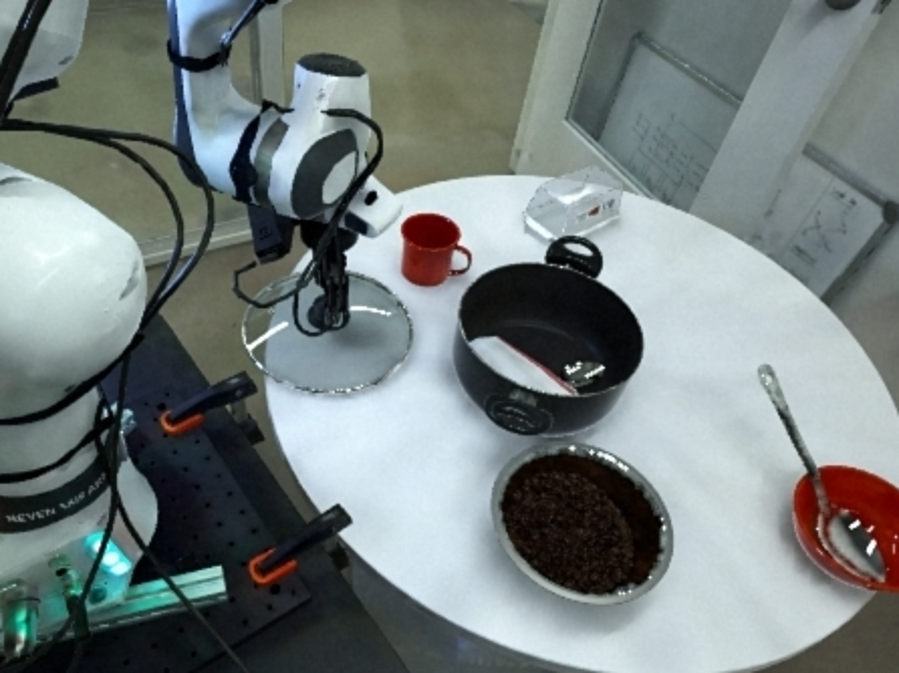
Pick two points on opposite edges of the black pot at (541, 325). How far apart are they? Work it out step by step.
True size ≈ 26.0 cm
Opposite edges: (461, 387), (628, 304)
Size in pixels = sqrt((628 - 461)^2 + (387 - 304)^2) = 186 px
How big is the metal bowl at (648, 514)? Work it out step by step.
True size ≈ 19.9 cm
Opposite edges: (515, 455), (649, 590)
Size in pixels = sqrt((649 - 515)^2 + (590 - 455)^2) = 190 px
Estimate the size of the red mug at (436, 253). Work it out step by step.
True size ≈ 11.2 cm
Opposite edges: (436, 214), (436, 286)
Size in pixels = 286 - 214 = 72 px
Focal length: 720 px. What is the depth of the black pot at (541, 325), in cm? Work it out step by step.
Distance = focal length * true size / size in pixels = 720 * 26.0 / 186 = 100.6 cm
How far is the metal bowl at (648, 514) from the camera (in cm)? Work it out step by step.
Distance = focal length * true size / size in pixels = 720 * 19.9 / 190 = 75.4 cm
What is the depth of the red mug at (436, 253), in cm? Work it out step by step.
Distance = focal length * true size / size in pixels = 720 * 11.2 / 72 = 112.0 cm
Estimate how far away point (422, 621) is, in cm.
150.4
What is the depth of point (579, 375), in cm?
101.8
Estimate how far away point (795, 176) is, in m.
1.80
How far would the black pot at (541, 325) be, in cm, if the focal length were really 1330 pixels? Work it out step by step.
Distance = focal length * true size / size in pixels = 1330 * 26.0 / 186 = 185.9 cm
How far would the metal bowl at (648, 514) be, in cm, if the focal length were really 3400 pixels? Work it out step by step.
Distance = focal length * true size / size in pixels = 3400 * 19.9 / 190 = 356.1 cm
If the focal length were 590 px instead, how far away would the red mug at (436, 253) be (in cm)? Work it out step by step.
Distance = focal length * true size / size in pixels = 590 * 11.2 / 72 = 91.8 cm
